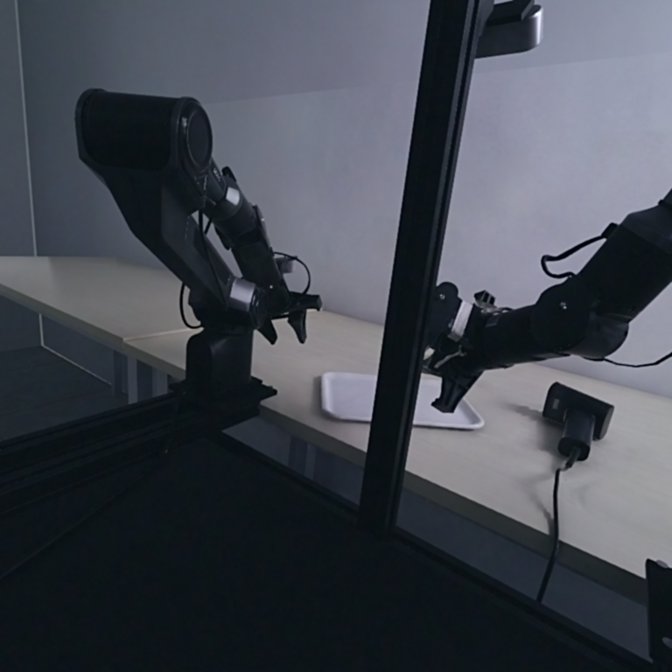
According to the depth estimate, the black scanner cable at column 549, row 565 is 16 inches from the camera.
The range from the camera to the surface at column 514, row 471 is 22 inches.
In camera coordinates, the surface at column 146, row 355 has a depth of 33 inches.
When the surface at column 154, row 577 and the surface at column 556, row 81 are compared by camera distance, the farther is the surface at column 556, row 81.
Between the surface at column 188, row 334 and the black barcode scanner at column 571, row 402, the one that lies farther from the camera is the surface at column 188, row 334.
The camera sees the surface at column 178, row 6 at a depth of 65 inches.
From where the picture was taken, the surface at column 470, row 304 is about 18 inches away.
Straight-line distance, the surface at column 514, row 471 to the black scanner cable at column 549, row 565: 6 inches.
